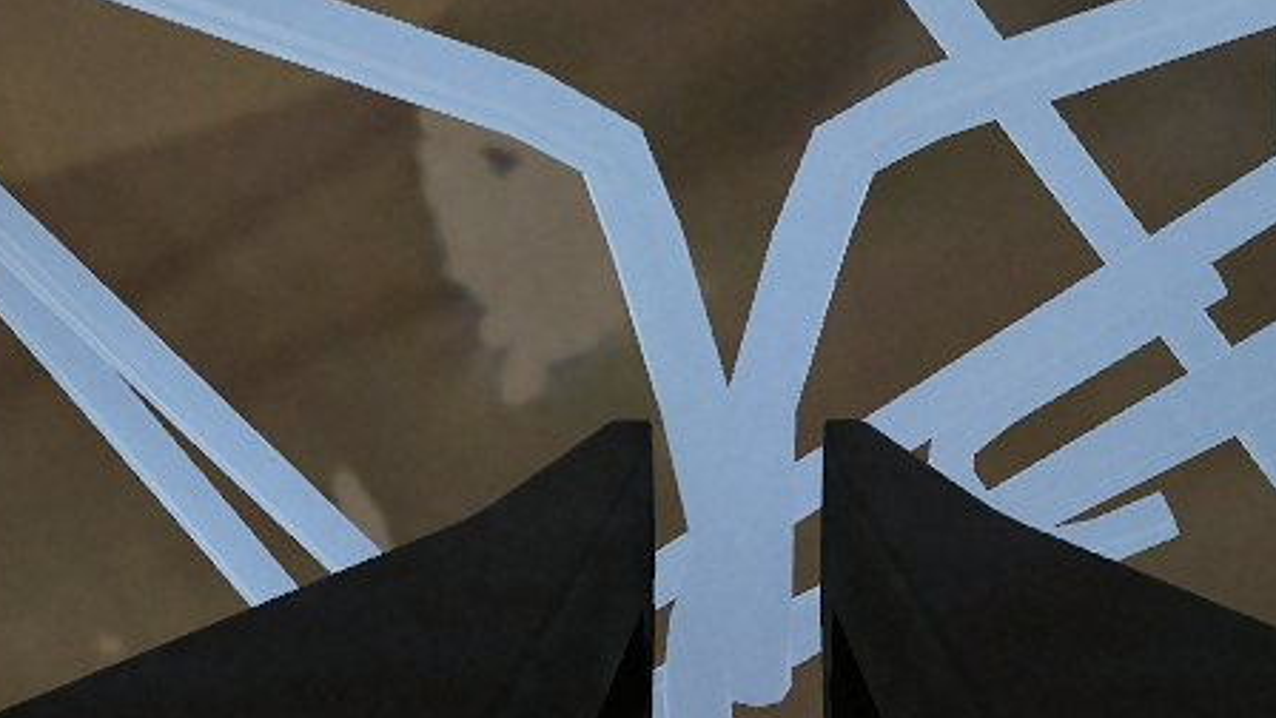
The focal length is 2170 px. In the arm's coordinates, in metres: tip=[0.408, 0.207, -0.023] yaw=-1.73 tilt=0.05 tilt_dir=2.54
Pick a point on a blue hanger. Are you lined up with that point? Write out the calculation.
Blue hanger: pixel (1183, 406)
Going straight down, the gripper lands at: (748, 168)
Error right in the image ≈ 0.035 m
Error up in the image ≈ -0.006 m
Image right, in the arm's axes = (cos(yaw), sin(yaw)) = (cos(-1.73), sin(-1.73)) = (-0.159, -0.987)
Image up, in the arm's axes = (-sin(yaw), cos(yaw)) = (0.987, -0.159)
Move = error right * image right + error up * image up = 0.035 * (-0.159, -0.987) + (-0.006) * (0.987, -0.159) = (-0.011, -0.034) m
Goal = tip + move = (0.408, 0.207) + (-0.011, -0.034) = (0.397, 0.173) m
Length of the move = sqrt((-0.011)^2 + (-0.034)^2) = 0.036 m
Lined up (within 0.02 m)? 0.036 >= 0.02, so no
